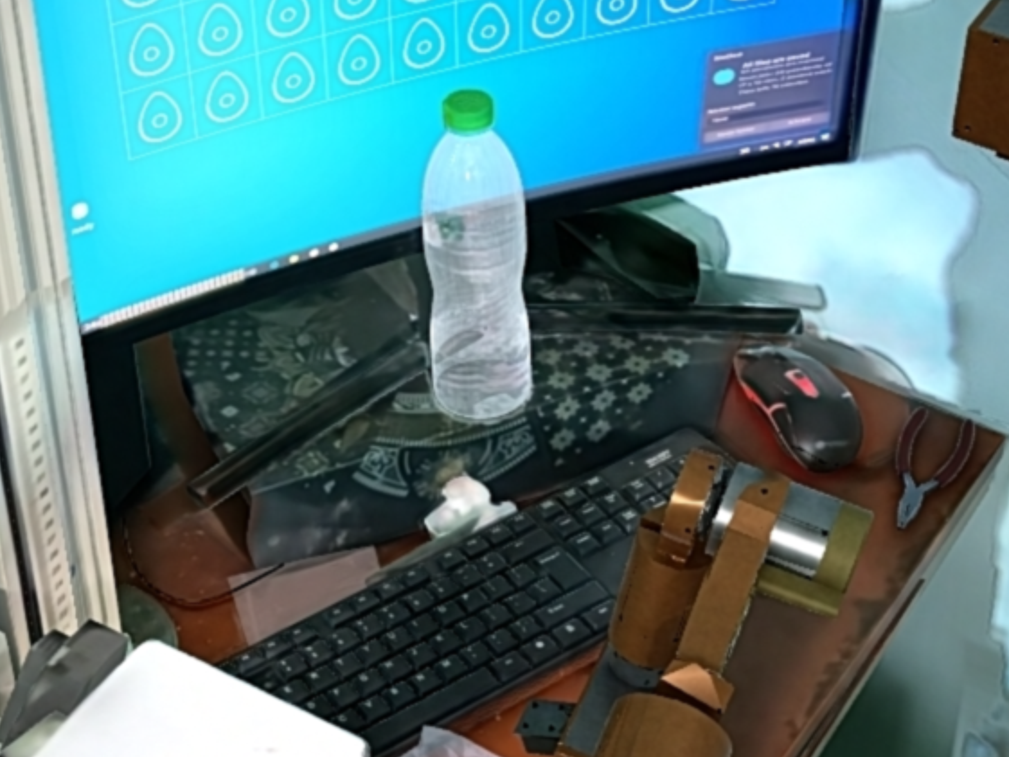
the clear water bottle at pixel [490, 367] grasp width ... 0.06 m.
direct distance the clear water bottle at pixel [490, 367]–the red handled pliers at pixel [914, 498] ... 0.31 m.
